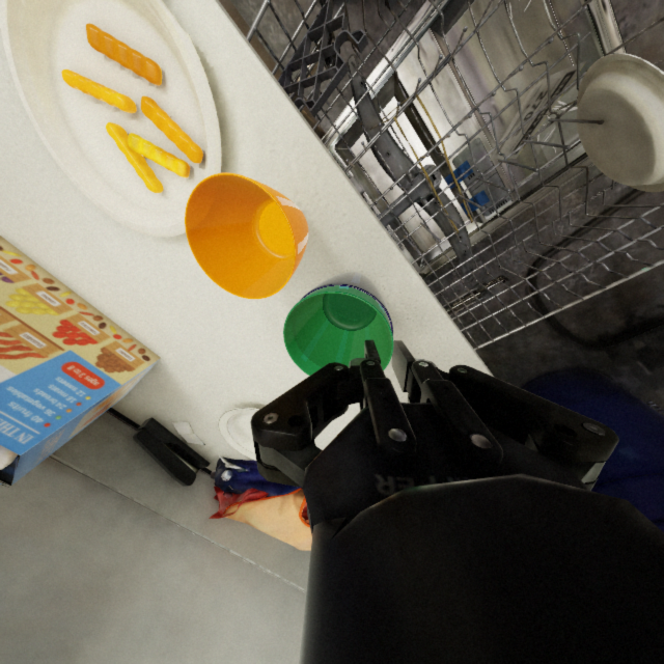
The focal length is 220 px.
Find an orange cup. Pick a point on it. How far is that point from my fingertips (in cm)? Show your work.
Where the fingertips would meet: pixel (384, 352), depth ≈ 17.1 cm
Orange cup: pixel (248, 265), depth ≈ 19.6 cm
Forward = object depth − fingertip depth = 19.6 − 17.1 = 2.5 cm
Right of the fingertips ≈ -11.3 cm
Down from the fingertips ≈ -7.4 cm
Straight-line distance = √(forward² + right² + down²) = √(2.5² + (-11.3)² + (-7.4)²) = 13.7 cm
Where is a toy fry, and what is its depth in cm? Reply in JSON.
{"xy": [137, 163], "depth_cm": 19.6}
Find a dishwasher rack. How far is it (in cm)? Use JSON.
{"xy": [400, 172], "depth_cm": 42.8}
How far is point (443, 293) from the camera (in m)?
1.074
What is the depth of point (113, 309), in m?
0.314
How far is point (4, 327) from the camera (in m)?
0.247
